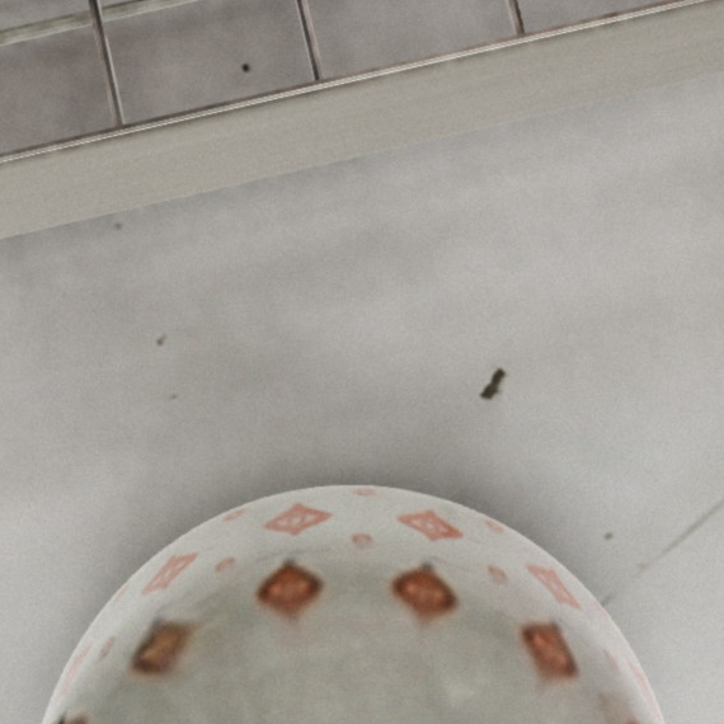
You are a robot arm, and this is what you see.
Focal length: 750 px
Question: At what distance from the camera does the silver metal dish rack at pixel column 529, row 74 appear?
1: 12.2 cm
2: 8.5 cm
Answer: 1

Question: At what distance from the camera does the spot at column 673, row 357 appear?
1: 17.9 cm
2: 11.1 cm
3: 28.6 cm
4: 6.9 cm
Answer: 1

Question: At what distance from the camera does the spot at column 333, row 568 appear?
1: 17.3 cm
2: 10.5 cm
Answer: 2

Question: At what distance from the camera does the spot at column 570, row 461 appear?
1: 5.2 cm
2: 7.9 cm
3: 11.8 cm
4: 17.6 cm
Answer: 4

